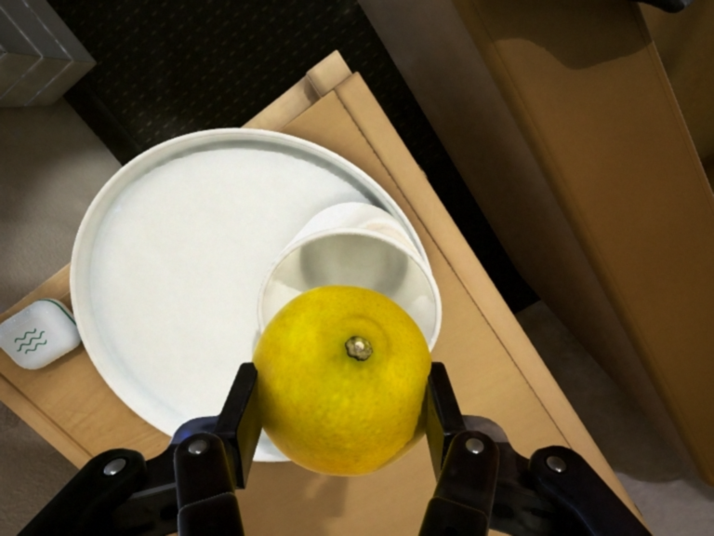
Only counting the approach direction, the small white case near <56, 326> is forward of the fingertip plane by 6.0 inches.
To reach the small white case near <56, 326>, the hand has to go left.
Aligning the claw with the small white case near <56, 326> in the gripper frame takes 8.5 inches left and 2.4 inches down.
